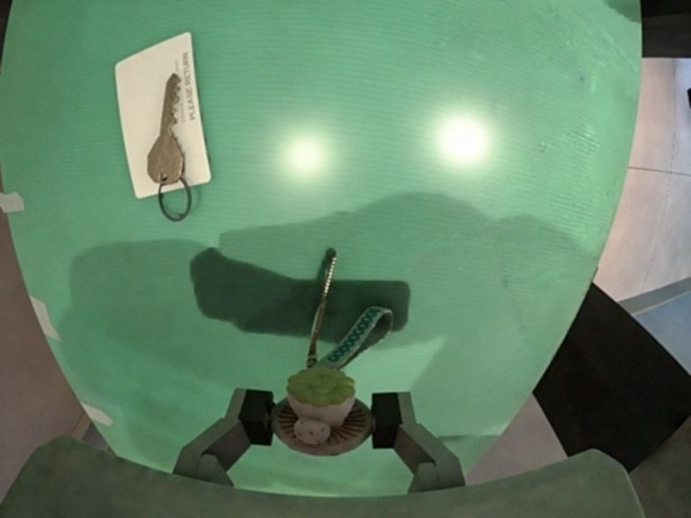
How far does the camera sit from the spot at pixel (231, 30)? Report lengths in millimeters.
117 millimeters
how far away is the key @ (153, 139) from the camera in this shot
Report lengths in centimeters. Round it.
14 centimeters
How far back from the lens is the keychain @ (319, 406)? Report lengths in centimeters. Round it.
9 centimeters
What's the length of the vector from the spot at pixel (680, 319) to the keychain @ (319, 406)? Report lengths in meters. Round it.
1.75 meters
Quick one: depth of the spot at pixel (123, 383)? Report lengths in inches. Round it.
9 inches
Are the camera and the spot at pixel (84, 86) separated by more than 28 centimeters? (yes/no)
no
